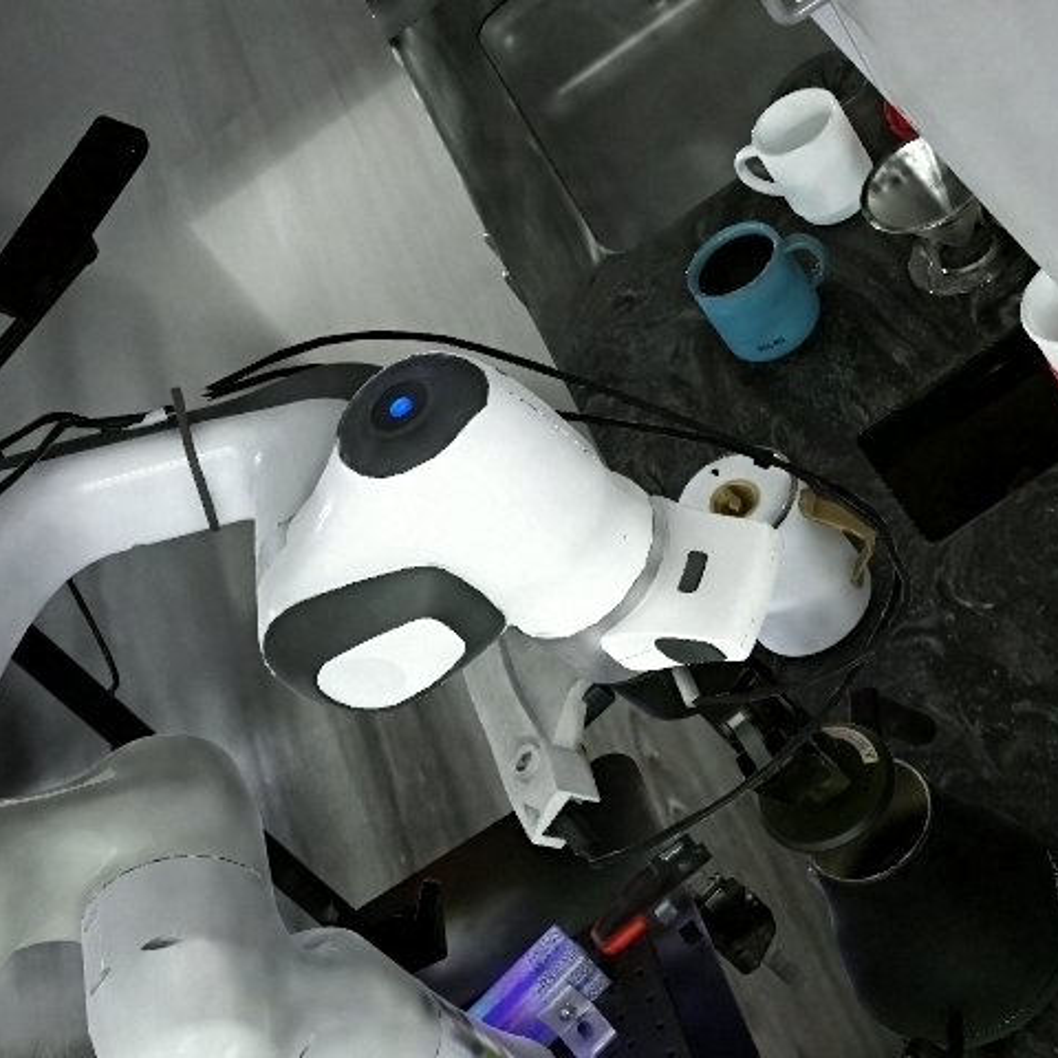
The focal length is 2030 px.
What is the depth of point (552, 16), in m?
2.230
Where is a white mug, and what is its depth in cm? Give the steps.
Location: (794, 124)
Edges: (786, 201), (841, 110)
Size in pixels = √((841 − 786)² + (201 − 110)²) = 106 px
True size ≈ 9.0 cm
Distance = focal length × true size ÷ size in pixels = 2030 × 9.0 ÷ 106 = 172.4 cm
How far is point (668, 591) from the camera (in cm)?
92.8
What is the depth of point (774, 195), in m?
1.733
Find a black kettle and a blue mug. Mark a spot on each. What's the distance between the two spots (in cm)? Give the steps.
Black kettle: at (990, 893), depth ≈ 114.9 cm
Blue mug: at (757, 270), depth ≈ 166.0 cm
Offset across the image ≈ 43.5 cm
Depth offset = 166.0 − 114.9 = 51.1 cm
Total distance = √(offset across the image² + depth offset²) = √(43.5² + 51.1²) = 67.1 cm
